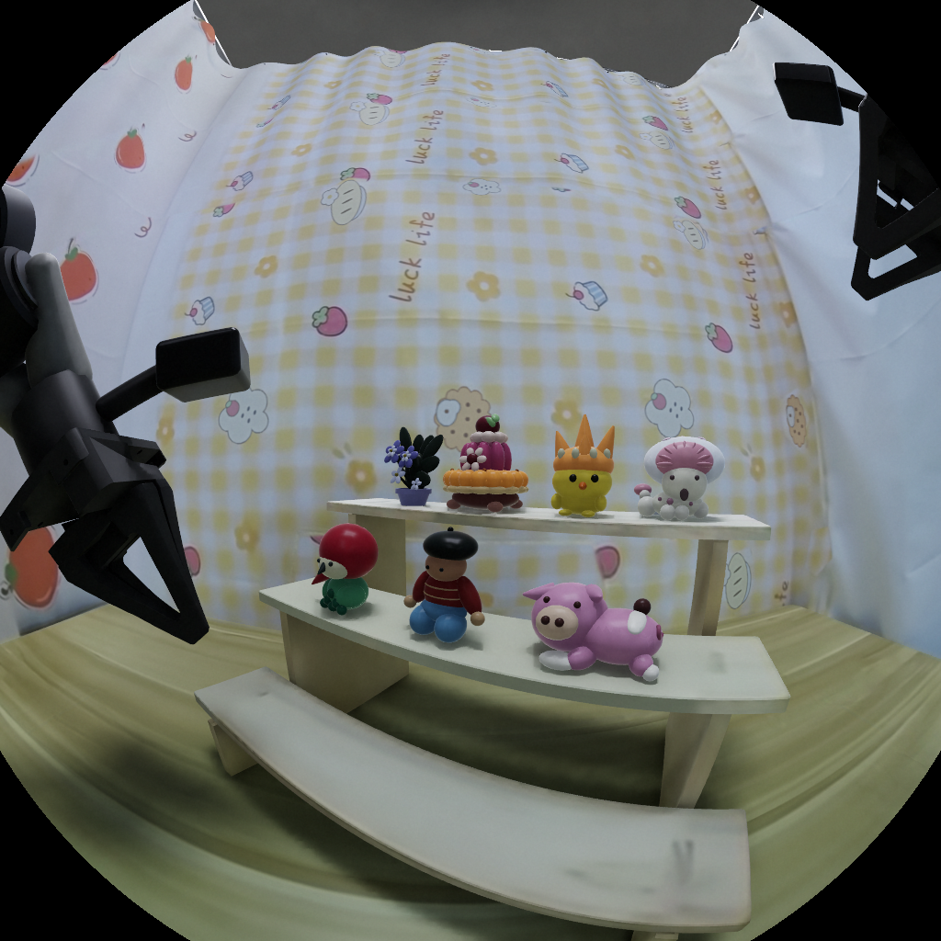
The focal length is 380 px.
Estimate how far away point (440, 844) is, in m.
0.09
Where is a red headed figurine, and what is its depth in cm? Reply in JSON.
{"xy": [352, 552], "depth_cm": 19.3}
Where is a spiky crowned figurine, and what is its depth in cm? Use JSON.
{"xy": [571, 481], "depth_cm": 20.6}
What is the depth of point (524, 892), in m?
0.07
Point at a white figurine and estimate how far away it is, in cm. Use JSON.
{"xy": [684, 485], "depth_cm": 17.8}
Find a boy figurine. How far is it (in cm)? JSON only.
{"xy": [446, 590], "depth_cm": 17.0}
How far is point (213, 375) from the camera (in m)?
0.13
